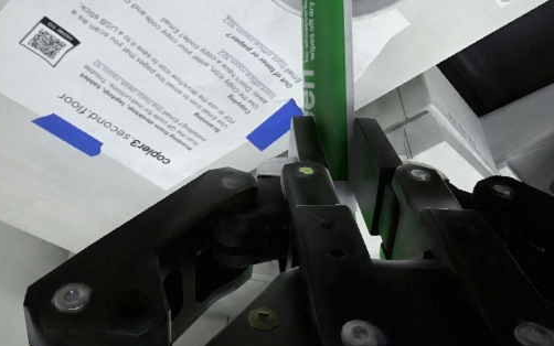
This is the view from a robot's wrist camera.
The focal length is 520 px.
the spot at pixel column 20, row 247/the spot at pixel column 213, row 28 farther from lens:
the spot at pixel column 20, row 247
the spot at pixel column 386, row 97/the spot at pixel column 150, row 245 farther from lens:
the spot at pixel column 386, row 97
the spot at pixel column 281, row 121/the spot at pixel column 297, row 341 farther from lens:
the spot at pixel column 281, row 121
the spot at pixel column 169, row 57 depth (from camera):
38.4 centimeters
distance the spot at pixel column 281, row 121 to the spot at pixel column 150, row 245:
35.1 centimeters
